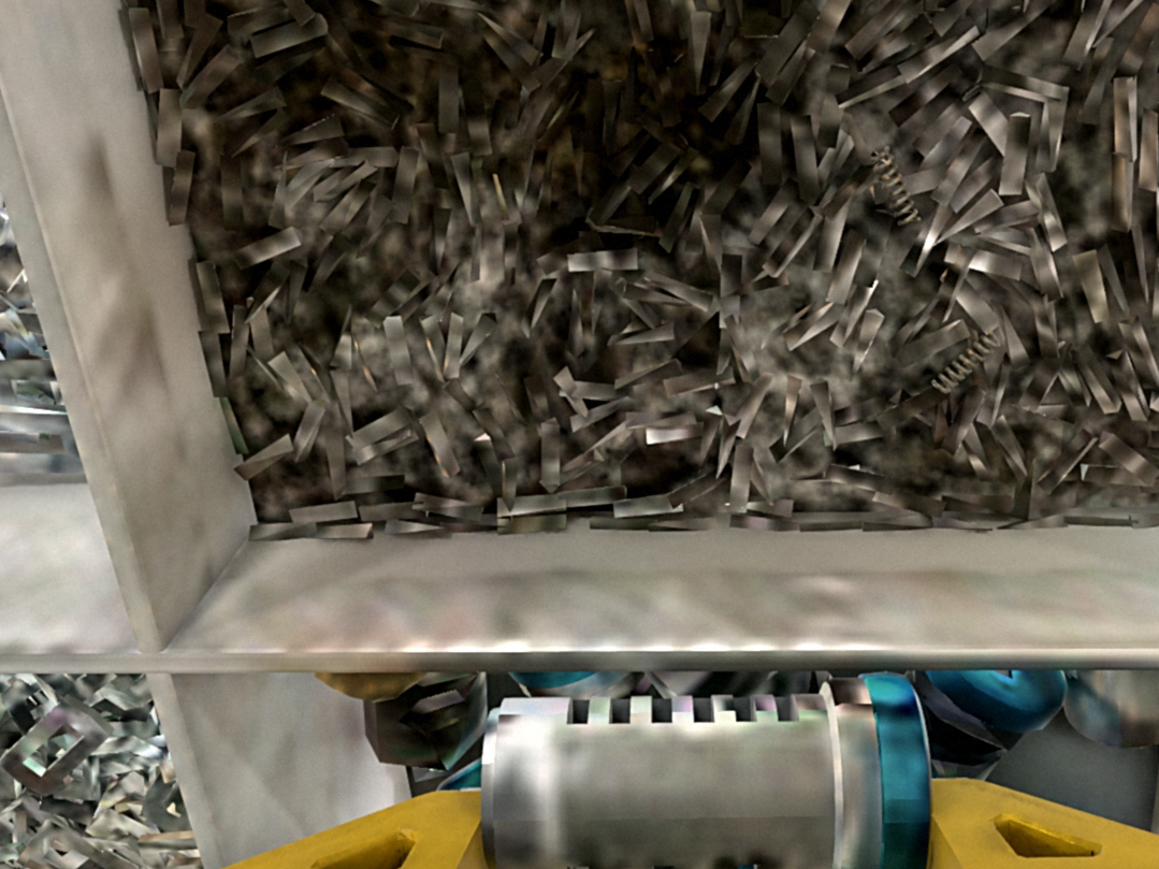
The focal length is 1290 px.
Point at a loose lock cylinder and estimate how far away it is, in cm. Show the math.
Location: (654, 797)
Edge pixels: (482, 767), (932, 787)
Span in the image = √((932 − 482)² + (787 − 767)²) = 450 px
Physical span ≈ 2.9 cm
Distance = focal length × physical span ÷ span in the image = 1290 × 2.9 ÷ 450 = 8.3 cm
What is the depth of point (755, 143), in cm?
9.7
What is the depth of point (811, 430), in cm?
10.1
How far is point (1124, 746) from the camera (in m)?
0.127
